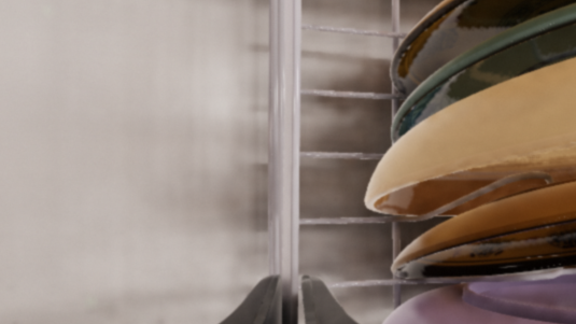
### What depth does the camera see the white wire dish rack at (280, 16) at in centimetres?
16.0 cm

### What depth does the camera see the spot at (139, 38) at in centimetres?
22.6 cm

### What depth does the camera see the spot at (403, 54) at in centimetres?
18.7 cm

